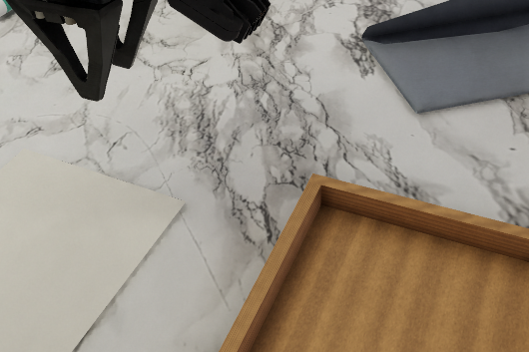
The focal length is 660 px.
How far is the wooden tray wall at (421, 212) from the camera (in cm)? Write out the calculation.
Actual size ≈ 1.9 cm
Edge pixels: (416, 231), (424, 201)
Apparent size = √((424 − 416)² + (231 − 201)²) = 31 px
Distance = focal length × actual size / apparent size = 660 × 1.9 / 31 = 40.5 cm
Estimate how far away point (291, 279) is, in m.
0.37
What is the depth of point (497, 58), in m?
0.53
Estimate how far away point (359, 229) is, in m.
0.39
